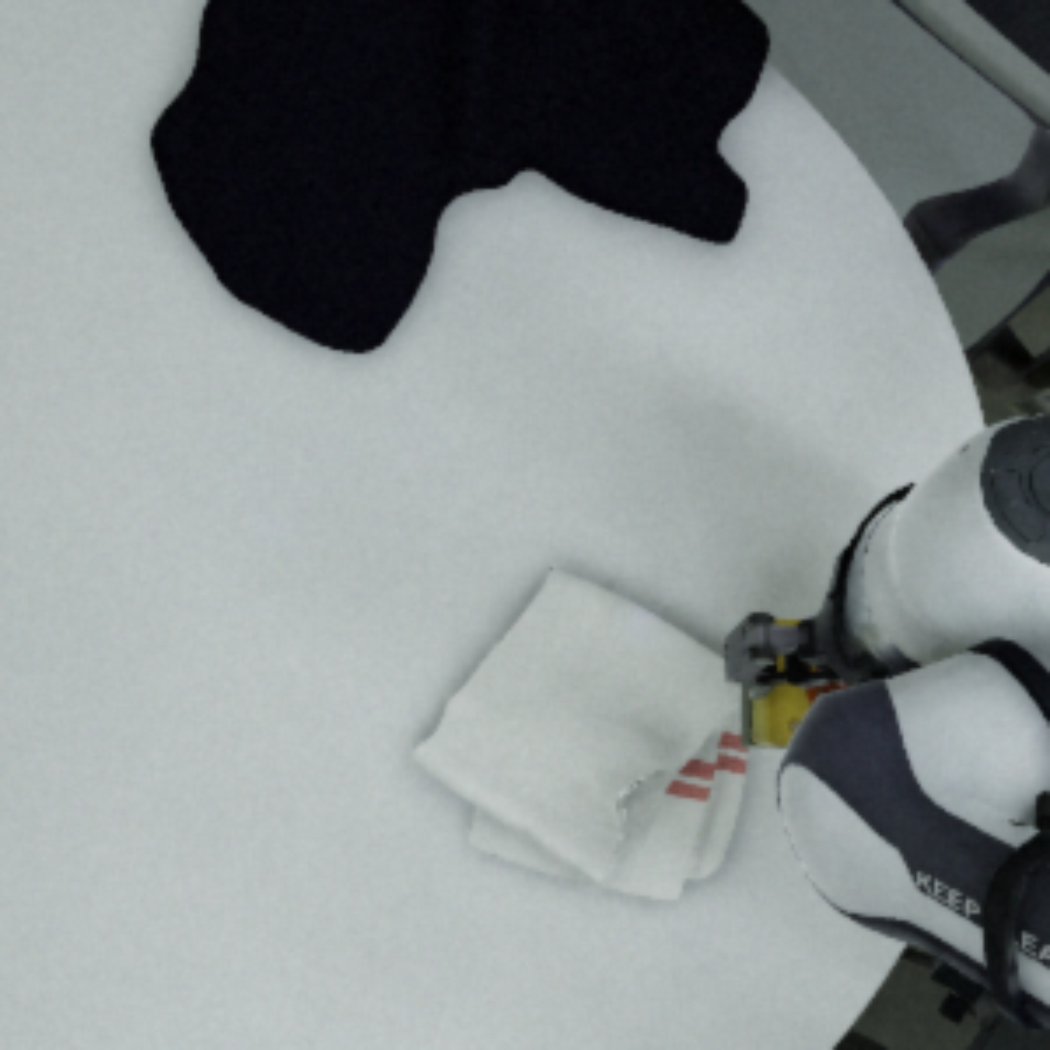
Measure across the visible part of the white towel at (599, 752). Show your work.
Physical size ≈ 19.2 cm
Opposite edges: (474, 672), (730, 836)
Size in pixels = √((730 − 474)² + (836 − 672)²) = 304 px
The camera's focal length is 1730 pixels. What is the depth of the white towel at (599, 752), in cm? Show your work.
Depth = focal length × physical size ÷ size in pixels = 1730 × 19.2 ÷ 304 = 109.3 cm
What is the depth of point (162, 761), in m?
1.06
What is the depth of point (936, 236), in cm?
119.2
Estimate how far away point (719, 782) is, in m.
1.10
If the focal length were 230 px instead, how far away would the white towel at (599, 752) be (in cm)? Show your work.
Depth = focal length × physical size ÷ size in pixels = 230 × 19.2 ÷ 304 = 14.5 cm
